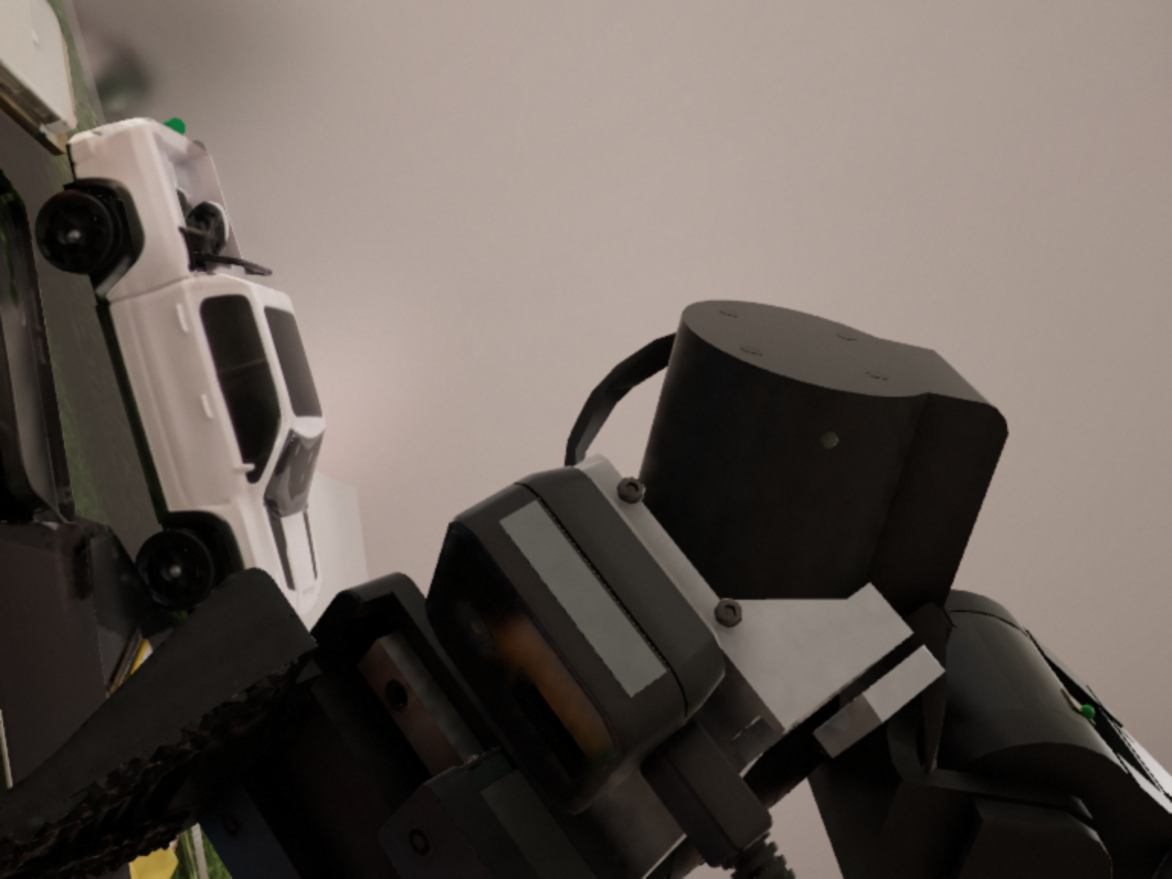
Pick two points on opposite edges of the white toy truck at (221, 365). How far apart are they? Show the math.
Real size ~ 9.5 cm
Opposite edges: (120, 396), (301, 341)
Size in the image = sqrt((301 - 120)**2 + (396 - 341)**2) = 189 px
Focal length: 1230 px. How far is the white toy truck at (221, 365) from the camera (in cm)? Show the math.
Depth = focal length * real size / size in the image = 1230 * 9.5 / 189 = 61.8 cm
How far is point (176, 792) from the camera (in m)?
0.225
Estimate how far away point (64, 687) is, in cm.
47.5
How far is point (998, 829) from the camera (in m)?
0.267
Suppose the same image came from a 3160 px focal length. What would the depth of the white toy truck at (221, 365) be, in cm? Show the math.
Depth = focal length * real size / size in the image = 3160 * 9.5 / 189 = 158.8 cm
